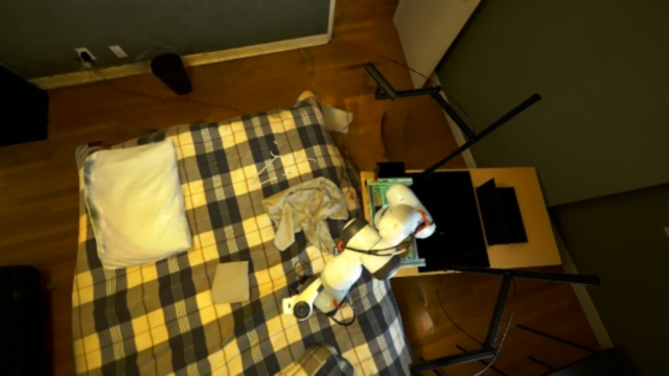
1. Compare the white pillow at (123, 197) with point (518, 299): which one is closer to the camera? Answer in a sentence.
Of the white pillow at (123, 197) and point (518, 299), the camera is closer to the white pillow at (123, 197).
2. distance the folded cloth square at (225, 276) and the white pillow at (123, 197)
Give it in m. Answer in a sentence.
The segment joining the folded cloth square at (225, 276) and the white pillow at (123, 197) has a length of 0.66m.
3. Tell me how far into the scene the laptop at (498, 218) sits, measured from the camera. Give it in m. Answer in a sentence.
Relative to the camera, the laptop at (498, 218) sits at a depth of 1.29m.
